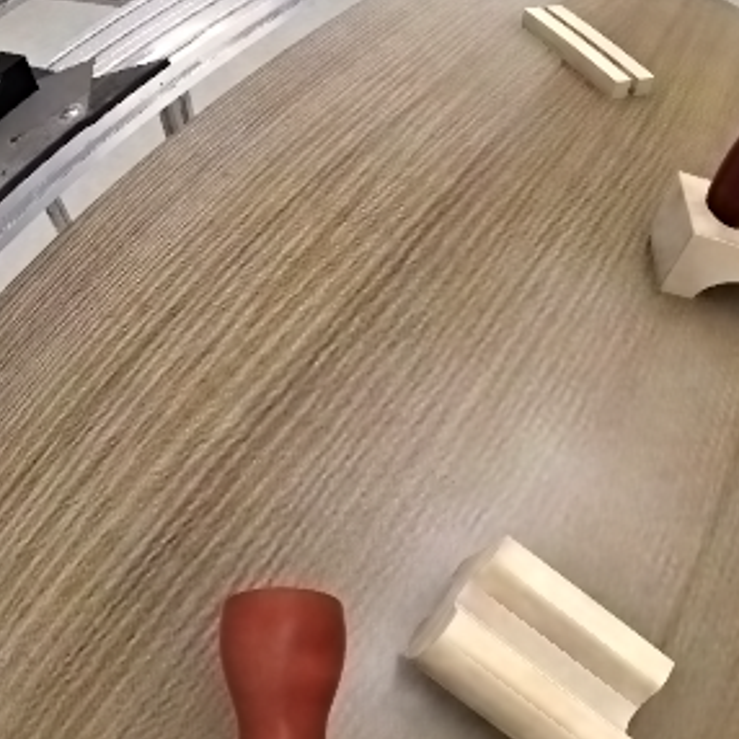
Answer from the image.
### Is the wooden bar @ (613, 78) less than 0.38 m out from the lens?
yes

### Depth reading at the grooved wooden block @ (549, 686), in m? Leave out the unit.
0.106

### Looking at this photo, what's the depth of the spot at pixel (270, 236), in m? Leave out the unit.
0.206

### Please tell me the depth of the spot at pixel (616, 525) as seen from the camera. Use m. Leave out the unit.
0.159

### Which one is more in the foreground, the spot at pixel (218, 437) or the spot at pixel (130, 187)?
spot at pixel (218, 437)

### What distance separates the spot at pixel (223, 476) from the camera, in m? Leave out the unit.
0.162

